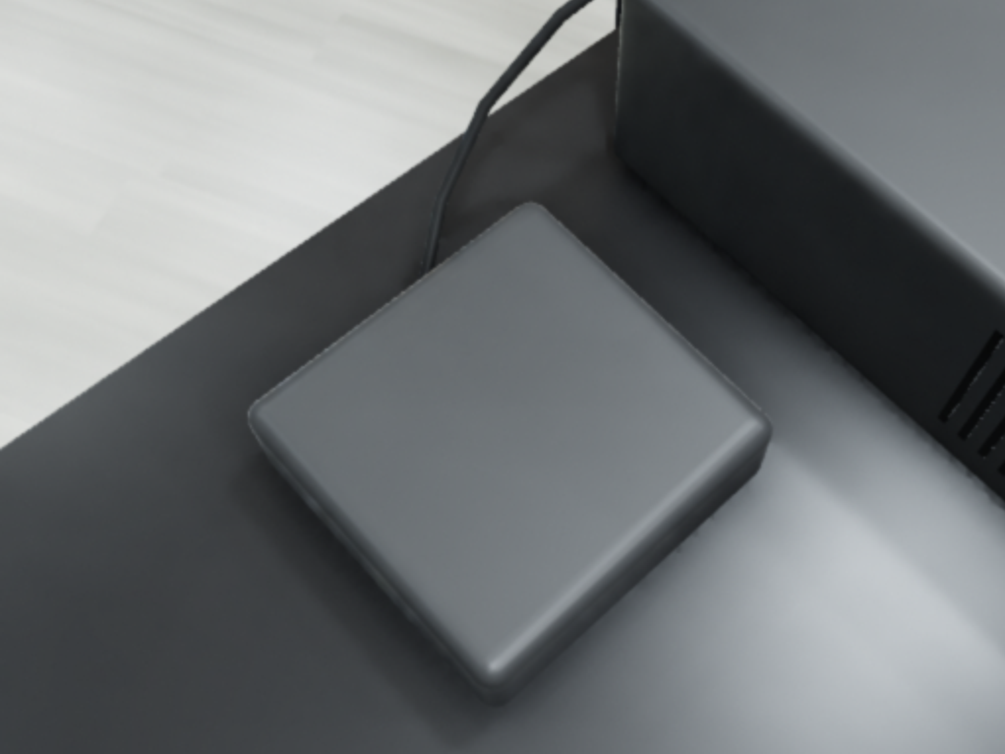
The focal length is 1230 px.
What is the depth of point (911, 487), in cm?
39.6
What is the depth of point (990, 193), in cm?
33.5
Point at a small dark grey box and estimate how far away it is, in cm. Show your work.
Pixel: (476, 434)
Opposite edges: (365, 568), (648, 306)
Apparent span = √((648 - 365)² + (568 - 306)²) = 386 px
True span ≈ 11.4 cm
Distance from the camera = focal length · true span / apparent span = 1230 · 11.4 / 386 = 36.3 cm
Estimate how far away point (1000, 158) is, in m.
0.341
